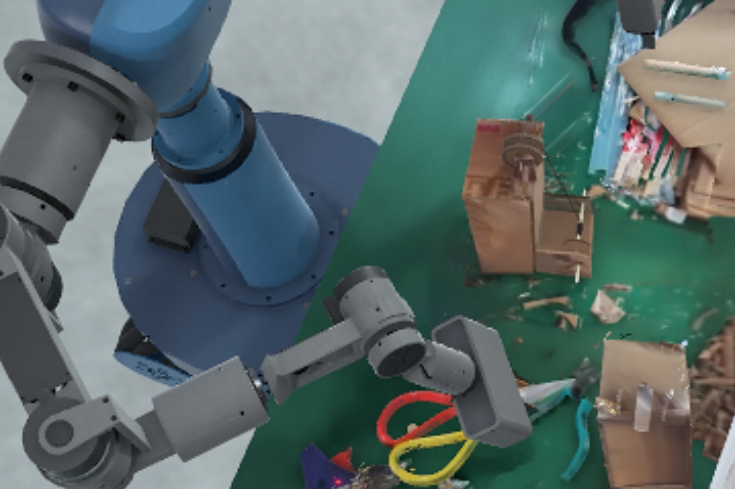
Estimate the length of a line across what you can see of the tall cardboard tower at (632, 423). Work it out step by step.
True size ≈ 9.1 cm
Edges: (597, 427), (689, 417)
Size in pixels = √((689 − 597)² + (427 − 417)²) = 93 px
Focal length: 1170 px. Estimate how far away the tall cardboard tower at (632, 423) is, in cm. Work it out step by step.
Distance from the camera = focal length × true size ÷ size in pixels = 1170 × 9.1 ÷ 93 = 114.5 cm
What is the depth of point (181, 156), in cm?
168.4
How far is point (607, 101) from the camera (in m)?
1.626
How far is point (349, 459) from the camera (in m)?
1.480
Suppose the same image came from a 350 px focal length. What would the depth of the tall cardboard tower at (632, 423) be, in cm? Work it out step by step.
Distance from the camera = focal length × true size ÷ size in pixels = 350 × 9.1 ÷ 93 = 34.2 cm
